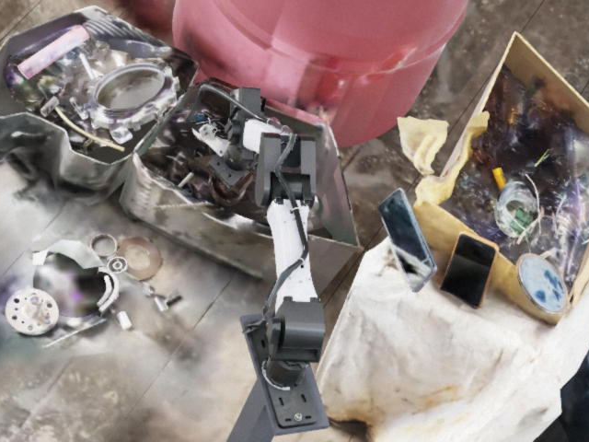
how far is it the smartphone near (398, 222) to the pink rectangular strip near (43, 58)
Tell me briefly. Close to 0.9 m.
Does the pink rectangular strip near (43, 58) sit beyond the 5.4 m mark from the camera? No
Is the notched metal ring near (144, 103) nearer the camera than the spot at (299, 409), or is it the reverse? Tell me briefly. Looks like the spot at (299, 409).
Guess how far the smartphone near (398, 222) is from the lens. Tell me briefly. 3.4 m.
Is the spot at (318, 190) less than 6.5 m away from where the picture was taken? Yes
